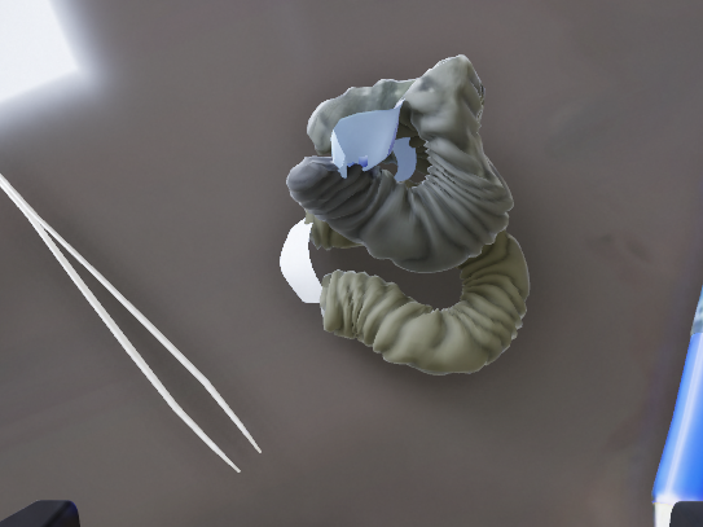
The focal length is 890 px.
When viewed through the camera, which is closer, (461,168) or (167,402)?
(461,168)

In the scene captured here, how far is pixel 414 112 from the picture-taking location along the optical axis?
0.196 m

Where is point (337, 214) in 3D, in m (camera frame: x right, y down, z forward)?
(-0.003, -0.011, 0.200)

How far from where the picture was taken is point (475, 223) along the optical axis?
0.196m

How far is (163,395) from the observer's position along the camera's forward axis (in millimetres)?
214

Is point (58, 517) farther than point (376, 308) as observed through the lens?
No

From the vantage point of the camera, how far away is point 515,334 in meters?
0.212

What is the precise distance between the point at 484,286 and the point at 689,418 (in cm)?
5.7

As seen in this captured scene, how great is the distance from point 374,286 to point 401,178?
28 mm

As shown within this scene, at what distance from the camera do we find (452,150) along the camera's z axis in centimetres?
19.3

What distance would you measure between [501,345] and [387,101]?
0.215 ft

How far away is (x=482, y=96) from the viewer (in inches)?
8.29

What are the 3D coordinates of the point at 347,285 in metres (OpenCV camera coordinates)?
(-0.001, 0.005, 0.212)

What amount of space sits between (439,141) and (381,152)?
13 millimetres

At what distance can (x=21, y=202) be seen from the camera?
8.81 inches

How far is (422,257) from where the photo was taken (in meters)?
0.201
